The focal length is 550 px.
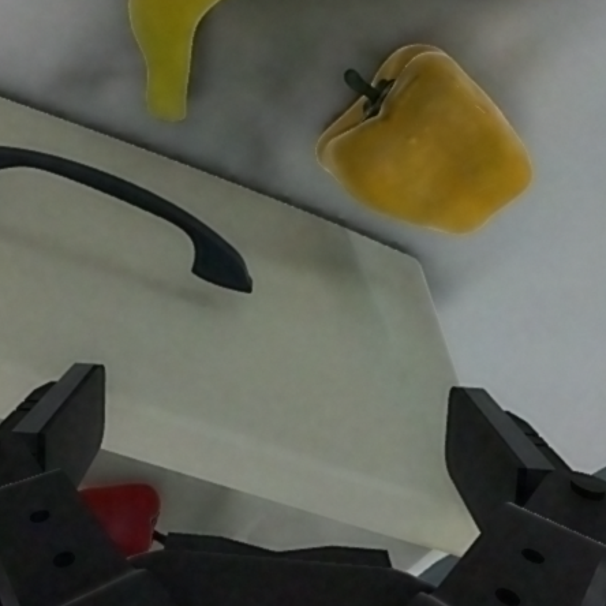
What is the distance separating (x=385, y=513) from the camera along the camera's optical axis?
0.21 meters

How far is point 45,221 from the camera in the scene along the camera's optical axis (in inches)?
8.08

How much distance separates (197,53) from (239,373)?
15.4cm

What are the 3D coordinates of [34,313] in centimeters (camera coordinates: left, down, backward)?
(9.1, 0.2, -17.7)

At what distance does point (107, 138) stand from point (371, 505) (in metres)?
0.20

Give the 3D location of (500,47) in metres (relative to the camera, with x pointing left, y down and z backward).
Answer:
(-0.091, -0.124, -0.254)

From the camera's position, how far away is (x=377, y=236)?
1.074 feet

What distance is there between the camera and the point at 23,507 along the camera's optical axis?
7.5 centimetres

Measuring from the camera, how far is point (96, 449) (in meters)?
0.14

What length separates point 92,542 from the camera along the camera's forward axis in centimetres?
7.1

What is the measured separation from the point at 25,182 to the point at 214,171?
0.11 metres

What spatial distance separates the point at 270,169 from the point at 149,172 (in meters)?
0.07

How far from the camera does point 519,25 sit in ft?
0.81

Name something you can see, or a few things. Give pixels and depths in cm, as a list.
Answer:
- orange yellow bell pepper (416, 149): 22.0 cm

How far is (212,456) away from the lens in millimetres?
191
